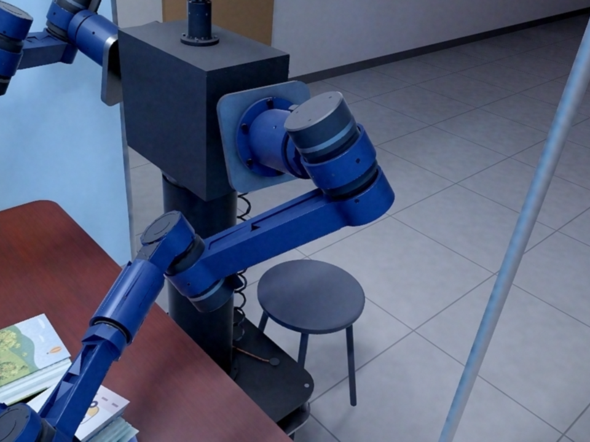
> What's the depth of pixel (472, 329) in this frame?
around 228.5 cm
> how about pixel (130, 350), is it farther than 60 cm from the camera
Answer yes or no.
yes
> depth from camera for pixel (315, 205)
around 78.4 cm
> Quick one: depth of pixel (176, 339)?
around 107.6 cm
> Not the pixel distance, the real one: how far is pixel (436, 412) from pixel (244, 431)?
around 118.2 cm
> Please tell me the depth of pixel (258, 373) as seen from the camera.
around 150.0 cm
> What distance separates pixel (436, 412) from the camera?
around 192.1 cm
